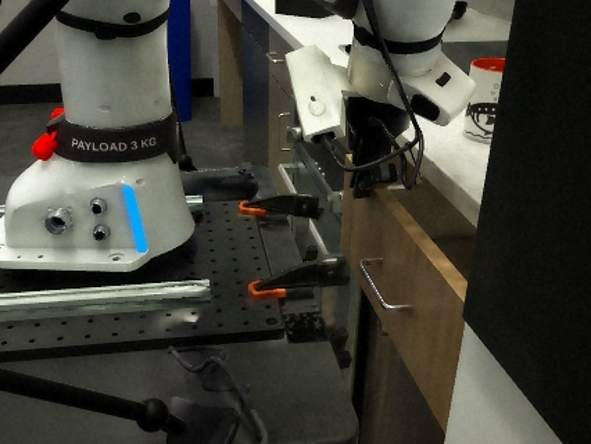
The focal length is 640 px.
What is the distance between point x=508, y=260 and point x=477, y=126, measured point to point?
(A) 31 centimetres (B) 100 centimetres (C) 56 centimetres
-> C
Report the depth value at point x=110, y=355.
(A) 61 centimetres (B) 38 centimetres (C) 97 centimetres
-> A
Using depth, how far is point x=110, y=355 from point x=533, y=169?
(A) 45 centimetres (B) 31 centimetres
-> A
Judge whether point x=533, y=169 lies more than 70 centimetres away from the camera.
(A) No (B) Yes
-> A
